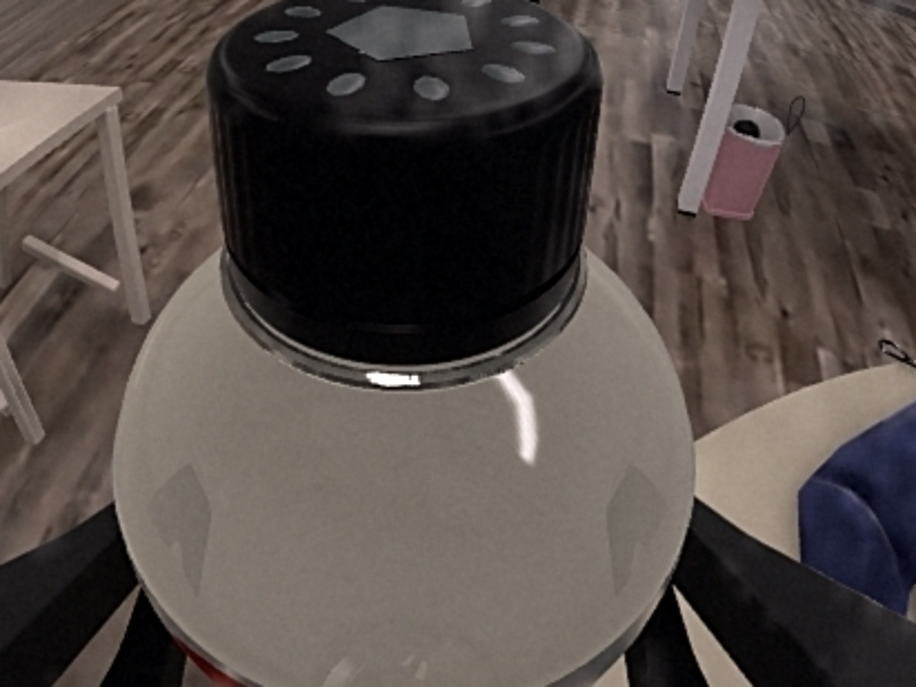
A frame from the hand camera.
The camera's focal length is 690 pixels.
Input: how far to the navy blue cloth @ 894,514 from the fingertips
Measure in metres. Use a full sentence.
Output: The distance from the fingertips to the navy blue cloth @ 894,514 is 0.299 m.
